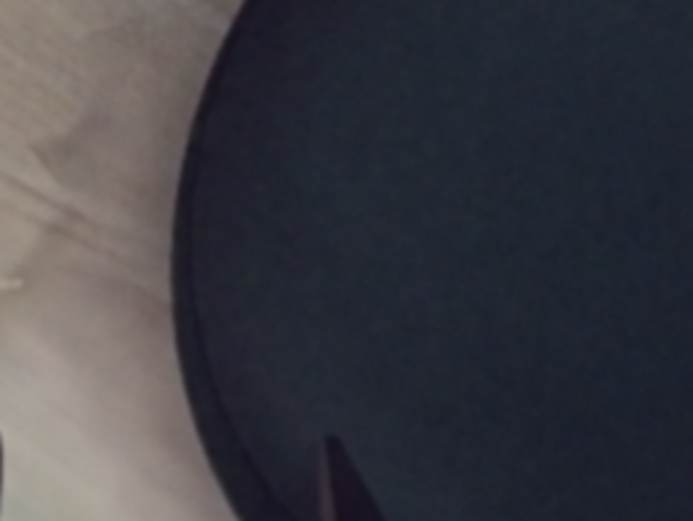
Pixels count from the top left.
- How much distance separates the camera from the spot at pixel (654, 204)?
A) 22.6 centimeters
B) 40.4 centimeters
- A) 22.6 centimeters
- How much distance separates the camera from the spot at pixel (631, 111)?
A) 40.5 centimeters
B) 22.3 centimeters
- B) 22.3 centimeters
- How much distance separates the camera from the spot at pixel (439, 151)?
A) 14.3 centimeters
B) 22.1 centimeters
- B) 22.1 centimeters
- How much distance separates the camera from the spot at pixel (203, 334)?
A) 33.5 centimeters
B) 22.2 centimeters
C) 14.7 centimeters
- B) 22.2 centimeters
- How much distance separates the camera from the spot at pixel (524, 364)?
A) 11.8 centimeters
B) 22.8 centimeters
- B) 22.8 centimeters
